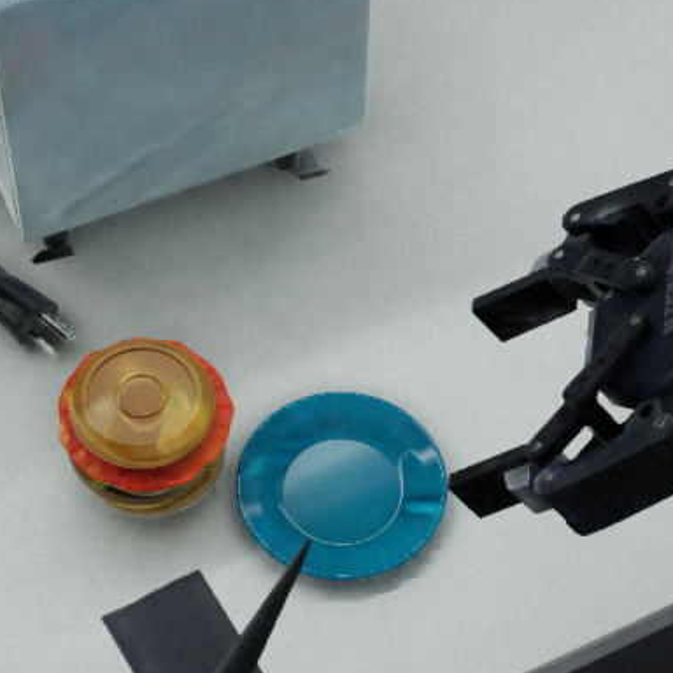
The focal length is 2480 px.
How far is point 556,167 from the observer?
1.26 m

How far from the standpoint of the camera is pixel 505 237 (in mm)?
1233

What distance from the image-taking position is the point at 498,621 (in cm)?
112.3

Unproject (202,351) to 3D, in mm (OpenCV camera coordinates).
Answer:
(-64, 7, 1196)

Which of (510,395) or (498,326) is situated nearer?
(498,326)

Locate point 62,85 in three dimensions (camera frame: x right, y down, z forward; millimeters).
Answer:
(-121, -111, 1102)

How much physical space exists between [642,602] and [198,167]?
0.974 ft

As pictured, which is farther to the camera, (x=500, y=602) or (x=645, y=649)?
(x=645, y=649)

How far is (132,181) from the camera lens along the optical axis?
1.18 meters

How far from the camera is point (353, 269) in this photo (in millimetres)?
1222

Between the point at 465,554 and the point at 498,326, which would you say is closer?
the point at 498,326

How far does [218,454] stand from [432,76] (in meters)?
0.28

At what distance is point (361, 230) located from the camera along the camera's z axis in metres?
1.23

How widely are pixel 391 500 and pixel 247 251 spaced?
15.6 cm

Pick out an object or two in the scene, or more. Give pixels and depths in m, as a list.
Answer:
- burger bun (132,388): 1.108 m
- power cord (21,321): 1.180 m
- small teal plate (319,474): 1.158 m

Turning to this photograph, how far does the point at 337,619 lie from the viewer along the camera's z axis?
112.2 centimetres

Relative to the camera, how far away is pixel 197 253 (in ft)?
4.02

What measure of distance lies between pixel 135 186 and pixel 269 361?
0.10 meters
